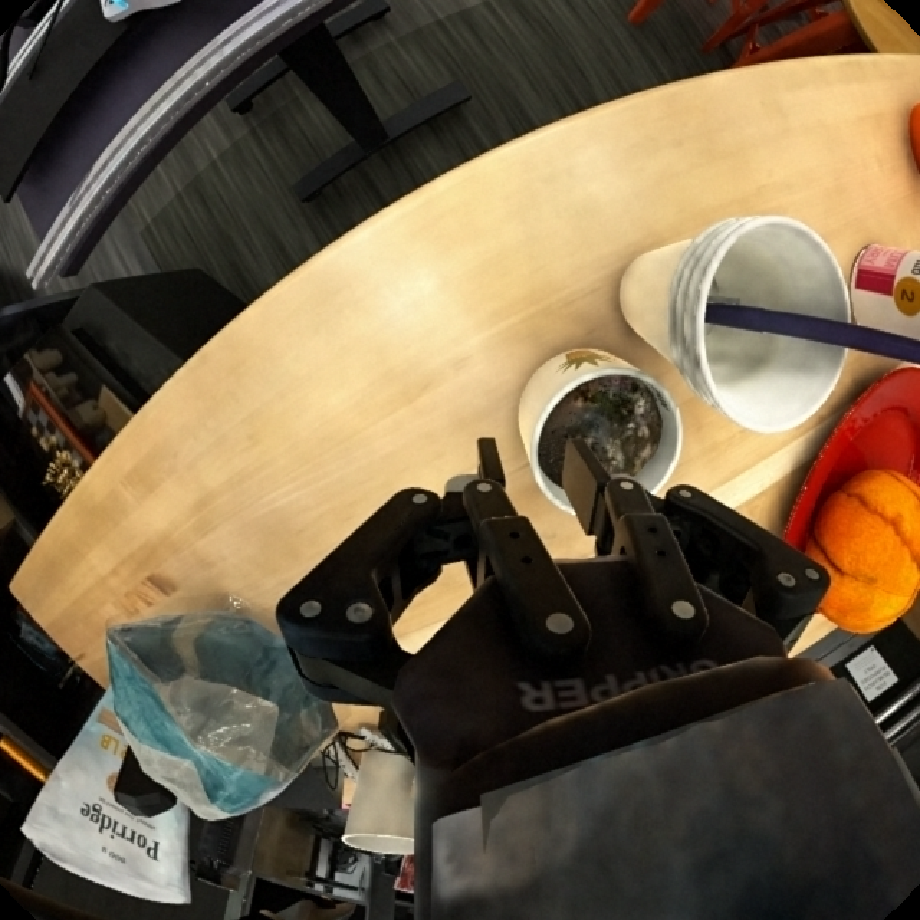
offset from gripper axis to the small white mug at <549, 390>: Right by 0.016 m, up by 0.016 m
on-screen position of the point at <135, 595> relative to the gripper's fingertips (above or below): Below
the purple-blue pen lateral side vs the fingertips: Right
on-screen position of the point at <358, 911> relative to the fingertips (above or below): Below
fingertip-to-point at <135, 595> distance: 0.400 m
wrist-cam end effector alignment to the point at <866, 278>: Right by 0.259 m, up by 0.107 m
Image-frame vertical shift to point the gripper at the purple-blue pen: Up
